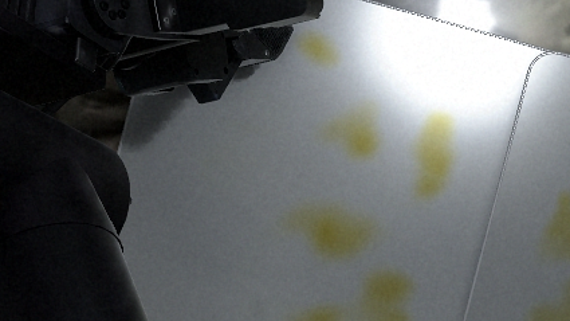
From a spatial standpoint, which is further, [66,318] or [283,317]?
[283,317]

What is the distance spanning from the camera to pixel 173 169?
2.605 ft

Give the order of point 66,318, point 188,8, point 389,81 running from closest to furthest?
point 66,318 → point 188,8 → point 389,81

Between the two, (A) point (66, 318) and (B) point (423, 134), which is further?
(B) point (423, 134)

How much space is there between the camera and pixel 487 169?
0.80m

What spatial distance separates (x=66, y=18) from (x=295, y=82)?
306 millimetres

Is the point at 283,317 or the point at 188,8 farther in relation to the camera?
the point at 283,317

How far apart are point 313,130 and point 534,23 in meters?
0.19

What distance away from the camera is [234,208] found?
0.80 meters

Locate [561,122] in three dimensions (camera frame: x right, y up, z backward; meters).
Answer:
(0.216, 0.030, -0.793)

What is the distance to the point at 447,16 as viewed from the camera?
79.9 cm

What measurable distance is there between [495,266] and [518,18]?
0.641 feet

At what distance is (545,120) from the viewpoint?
0.79 meters

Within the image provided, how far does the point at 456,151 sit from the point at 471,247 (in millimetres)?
76

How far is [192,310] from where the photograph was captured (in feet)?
2.61

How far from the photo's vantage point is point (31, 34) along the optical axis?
19.44 inches

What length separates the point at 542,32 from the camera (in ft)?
2.62

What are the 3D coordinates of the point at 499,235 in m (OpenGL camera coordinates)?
(0.167, -0.059, -0.794)

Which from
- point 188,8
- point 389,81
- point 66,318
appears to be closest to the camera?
point 66,318

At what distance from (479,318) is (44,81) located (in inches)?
16.26

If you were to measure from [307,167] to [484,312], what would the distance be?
178 mm

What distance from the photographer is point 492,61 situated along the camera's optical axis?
0.80 meters

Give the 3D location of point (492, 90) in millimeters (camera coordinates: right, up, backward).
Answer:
(162, 55, -796)
